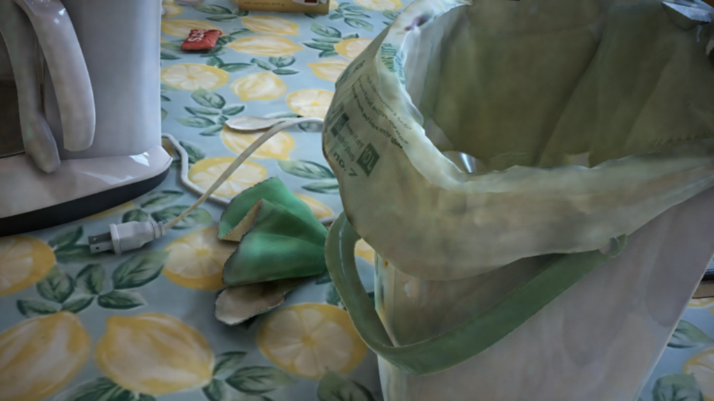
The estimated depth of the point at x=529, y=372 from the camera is 39.8 centimeters.
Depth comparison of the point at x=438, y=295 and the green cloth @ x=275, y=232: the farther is the green cloth @ x=275, y=232.
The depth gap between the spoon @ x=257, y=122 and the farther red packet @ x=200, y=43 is 14.3 centimeters.
